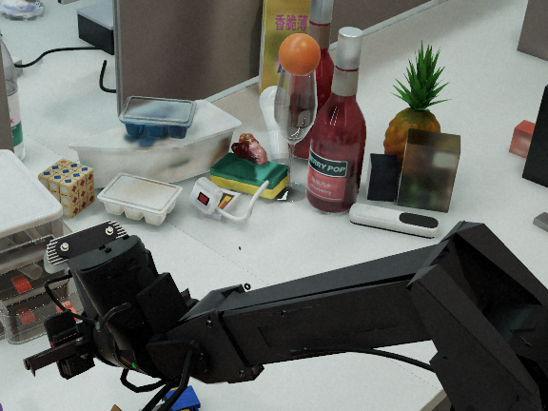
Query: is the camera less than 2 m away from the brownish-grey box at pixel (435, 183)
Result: yes
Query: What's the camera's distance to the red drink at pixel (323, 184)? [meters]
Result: The depth is 1.33 m.
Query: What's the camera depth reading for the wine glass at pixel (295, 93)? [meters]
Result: About 1.28 m from the camera.
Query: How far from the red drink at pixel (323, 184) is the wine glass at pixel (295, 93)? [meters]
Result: My estimate is 0.14 m.
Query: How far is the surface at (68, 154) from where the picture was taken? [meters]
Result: Depth: 1.46 m.
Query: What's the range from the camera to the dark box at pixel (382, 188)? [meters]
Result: Close to 1.38 m.
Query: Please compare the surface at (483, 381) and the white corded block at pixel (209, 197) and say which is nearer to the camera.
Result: The surface at (483, 381) is in front.
